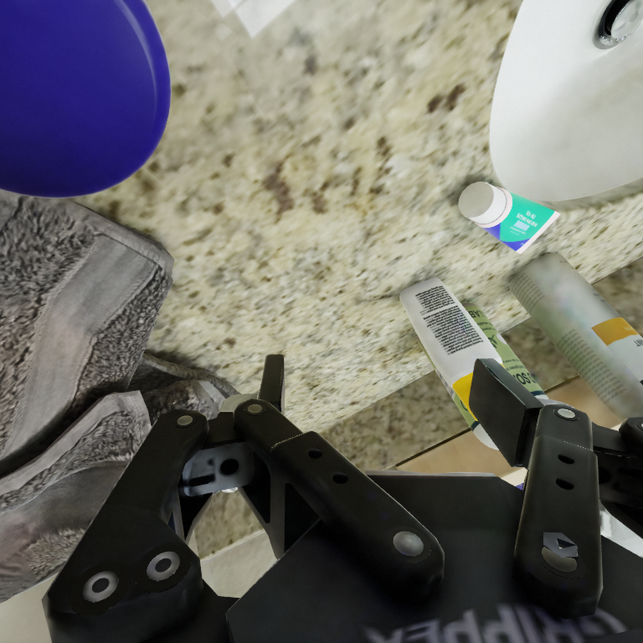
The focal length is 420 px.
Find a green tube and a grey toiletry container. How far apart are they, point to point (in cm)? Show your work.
Green tube: pixel (517, 219), depth ~ 28.8 cm
Grey toiletry container: pixel (625, 358), depth ~ 31.5 cm
Offset in the image plane ~ 13.7 cm
Depth offset = 31.5 - 28.8 = 2.7 cm
Distance = sqrt(offset in the image plane**2 + depth offset**2) = sqrt(13.7**2 + 2.7**2) = 14.0 cm
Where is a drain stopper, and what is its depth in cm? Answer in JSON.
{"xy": [626, 20], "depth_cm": 37.9}
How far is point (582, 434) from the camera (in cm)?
10.6
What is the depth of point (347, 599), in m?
0.066
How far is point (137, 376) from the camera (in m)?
0.313
